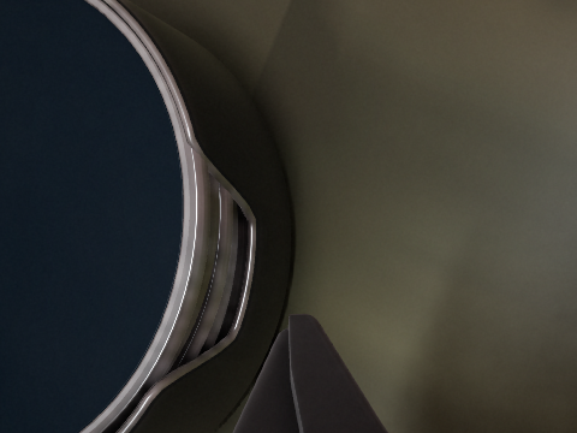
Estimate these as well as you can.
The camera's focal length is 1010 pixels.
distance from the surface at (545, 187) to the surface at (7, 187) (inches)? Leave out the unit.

4.2

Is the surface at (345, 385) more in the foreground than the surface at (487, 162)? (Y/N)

Y

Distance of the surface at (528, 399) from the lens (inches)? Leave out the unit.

7.9

